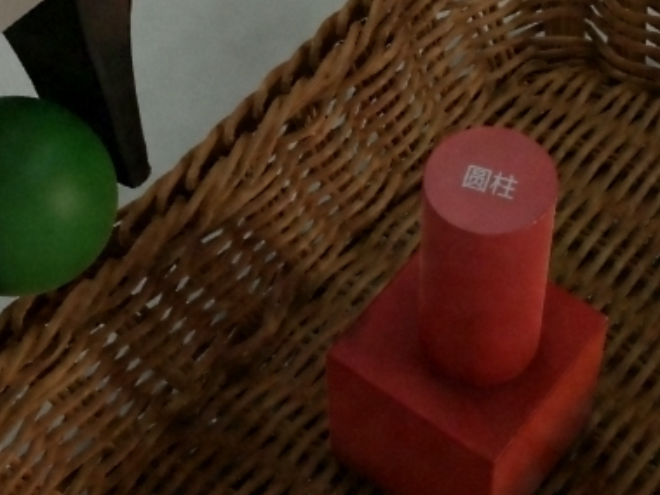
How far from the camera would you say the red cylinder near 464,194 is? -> Roughly 14.4 inches
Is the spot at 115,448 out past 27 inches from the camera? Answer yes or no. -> No
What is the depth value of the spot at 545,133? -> Roughly 20.4 inches
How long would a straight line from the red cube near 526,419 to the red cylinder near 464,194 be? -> Roughly 2.6 inches
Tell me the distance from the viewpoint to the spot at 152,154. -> Roughly 21.1 inches
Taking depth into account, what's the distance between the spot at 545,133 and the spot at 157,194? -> Roughly 5.1 inches
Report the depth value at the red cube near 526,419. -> Roughly 15.9 inches
